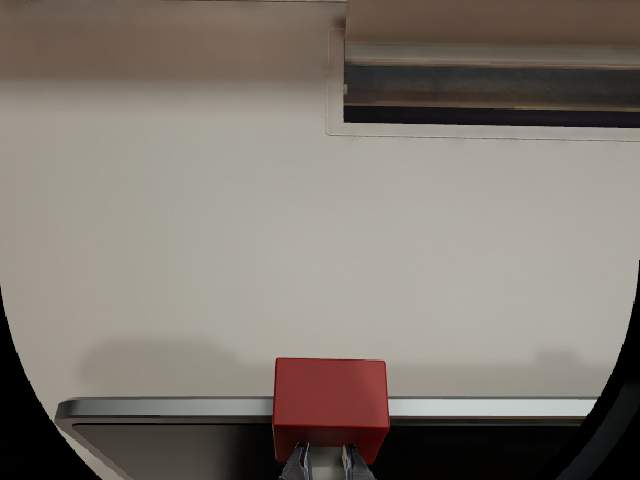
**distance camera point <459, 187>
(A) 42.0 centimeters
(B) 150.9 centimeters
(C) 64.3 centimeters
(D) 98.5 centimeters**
A

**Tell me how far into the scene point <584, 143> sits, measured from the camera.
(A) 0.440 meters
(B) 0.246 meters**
A

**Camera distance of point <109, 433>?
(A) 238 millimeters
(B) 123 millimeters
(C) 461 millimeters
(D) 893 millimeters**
B

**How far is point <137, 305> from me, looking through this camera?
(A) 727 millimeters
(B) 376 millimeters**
B

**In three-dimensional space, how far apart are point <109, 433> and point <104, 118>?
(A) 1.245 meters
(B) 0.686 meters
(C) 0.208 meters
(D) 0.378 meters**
D

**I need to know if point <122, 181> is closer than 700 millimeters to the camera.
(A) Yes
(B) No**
A

